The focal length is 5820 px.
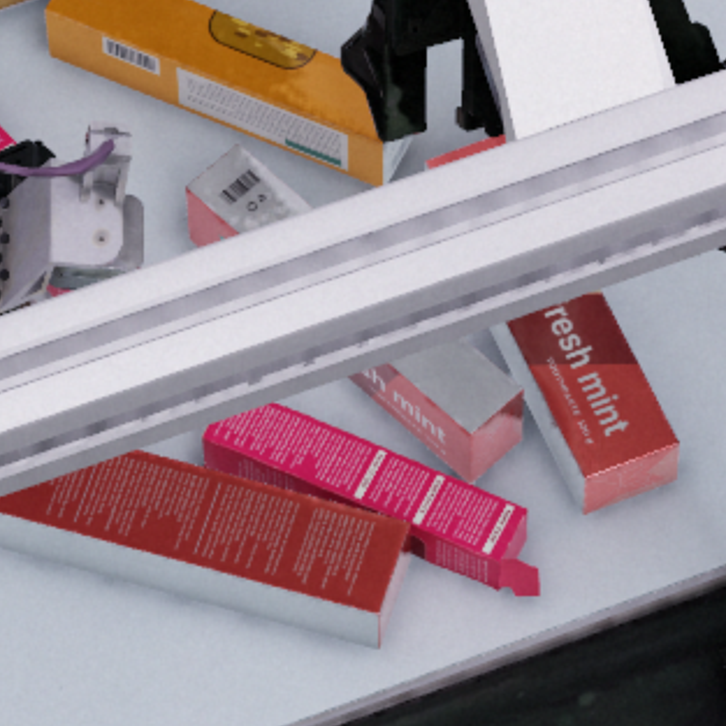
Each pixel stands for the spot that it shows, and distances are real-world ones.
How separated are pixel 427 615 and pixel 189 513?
127 millimetres

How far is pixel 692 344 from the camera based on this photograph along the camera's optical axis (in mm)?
2922

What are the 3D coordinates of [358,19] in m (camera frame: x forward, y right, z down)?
(3.022, -0.002, -0.178)

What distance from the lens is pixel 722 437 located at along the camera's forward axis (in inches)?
113.99

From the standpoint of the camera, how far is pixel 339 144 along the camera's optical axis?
9.683 ft

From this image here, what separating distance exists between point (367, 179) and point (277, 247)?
1.178m

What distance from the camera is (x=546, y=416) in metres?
2.871

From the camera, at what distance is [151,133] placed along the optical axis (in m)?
2.988

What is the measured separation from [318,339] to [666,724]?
105.4 centimetres

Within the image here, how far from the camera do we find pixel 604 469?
9.328ft

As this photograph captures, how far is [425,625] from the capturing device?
9.332 ft

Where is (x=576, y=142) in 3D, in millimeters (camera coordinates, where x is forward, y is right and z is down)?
(1810, 66, -69)

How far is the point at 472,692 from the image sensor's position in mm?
2845
